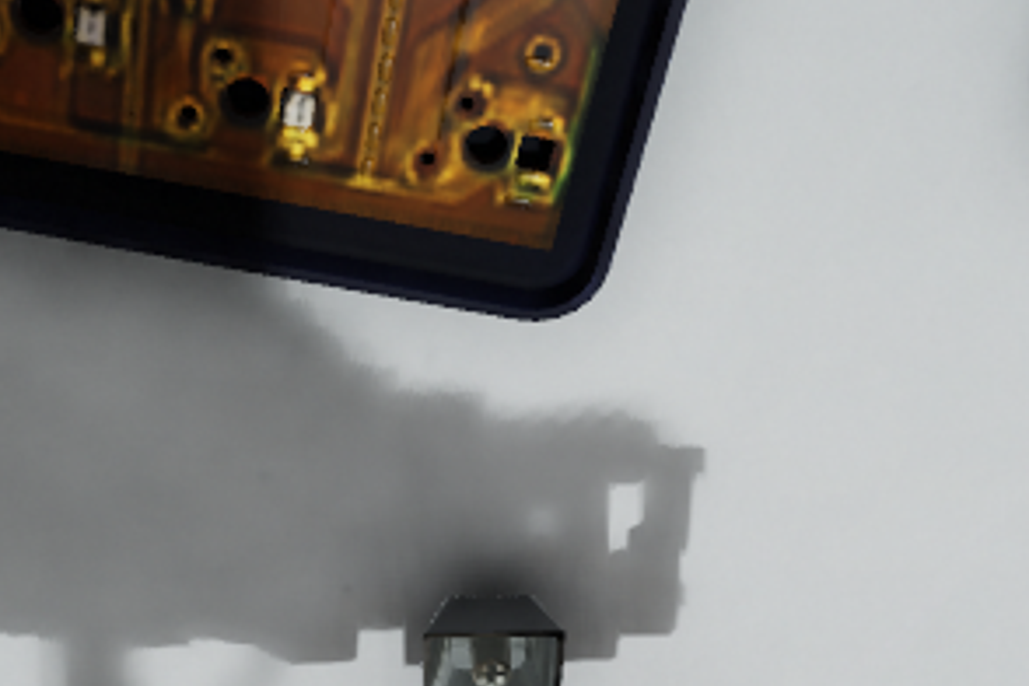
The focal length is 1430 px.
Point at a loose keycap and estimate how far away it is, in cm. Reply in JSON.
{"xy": [523, 642], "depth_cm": 19.4}
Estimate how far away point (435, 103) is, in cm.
13.1
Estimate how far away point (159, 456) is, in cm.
17.6
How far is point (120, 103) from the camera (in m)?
0.131
